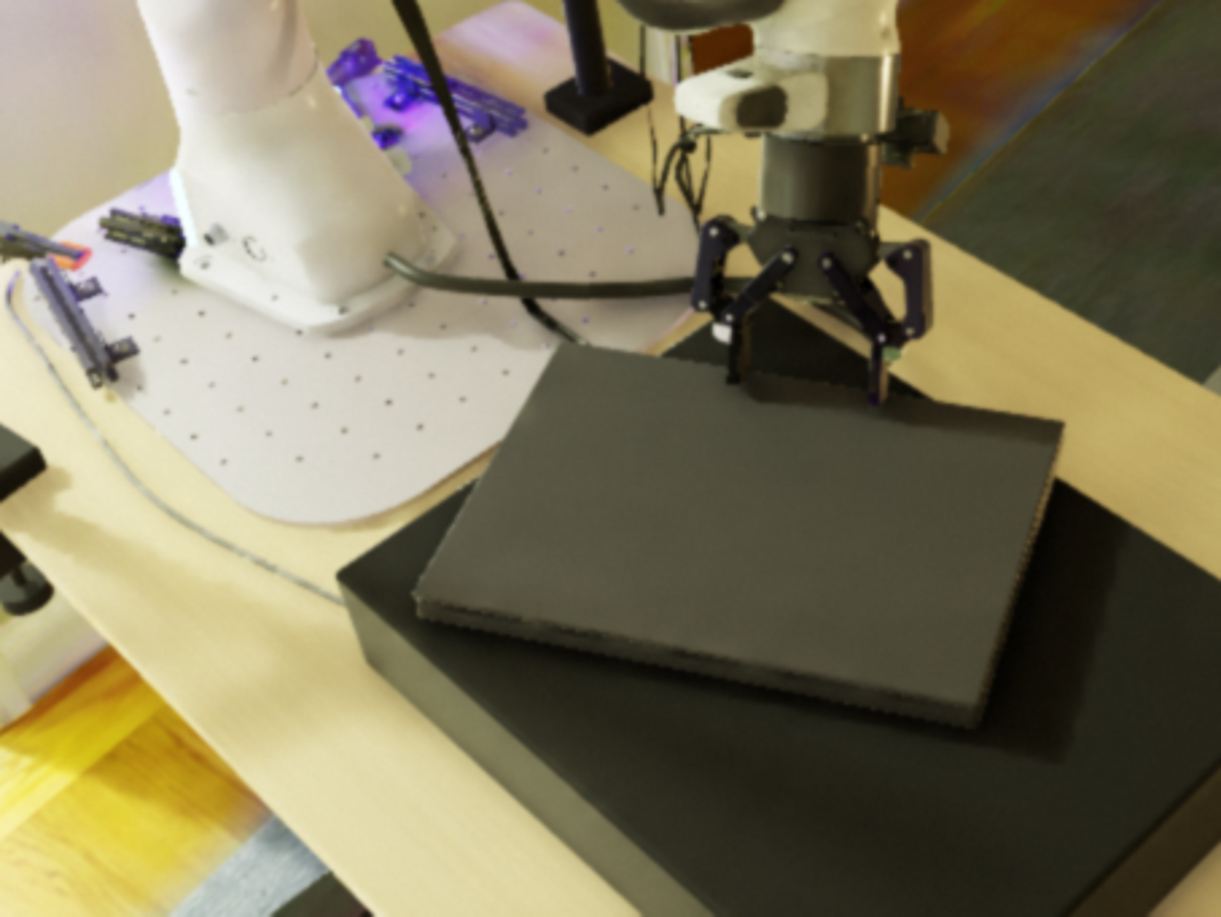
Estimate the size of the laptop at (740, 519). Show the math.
Physical size: about 34.2 cm
Edge pixels: (484, 468), (1024, 576)
Apparent size = sqrt((1024 - 484)^2 + (576 - 468)^2) = 551 px
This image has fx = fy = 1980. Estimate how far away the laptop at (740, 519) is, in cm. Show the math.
Distance = focal length * physical size / apparent size = 1980 * 34.2 / 551 = 122.9 cm
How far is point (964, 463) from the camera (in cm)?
120.3
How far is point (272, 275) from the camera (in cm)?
150.8
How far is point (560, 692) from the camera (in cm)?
112.2
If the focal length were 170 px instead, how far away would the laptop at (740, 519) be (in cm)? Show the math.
Distance = focal length * physical size / apparent size = 170 * 34.2 / 551 = 10.6 cm
